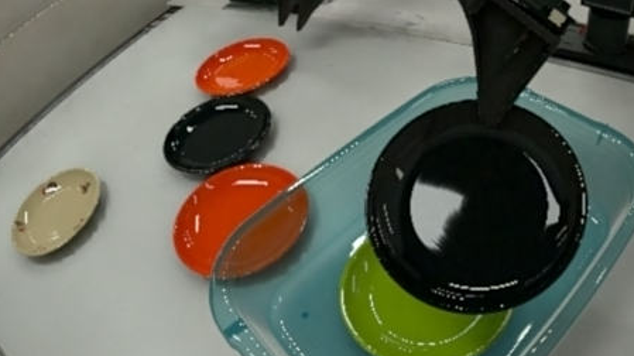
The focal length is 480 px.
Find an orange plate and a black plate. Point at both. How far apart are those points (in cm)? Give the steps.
Orange plate: pixel (271, 57), depth ≈ 72.3 cm
Black plate: pixel (424, 201), depth ≈ 33.2 cm
Difference in the image plane ≈ 27.8 cm
Depth difference = 72.3 - 33.2 = 39.1 cm
Distance = √(difference in the image plane² + depth difference²) = √(27.8² + 39.1²) = 48.0 cm
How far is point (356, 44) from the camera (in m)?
0.730
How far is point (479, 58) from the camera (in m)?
0.319
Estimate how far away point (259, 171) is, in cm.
53.0
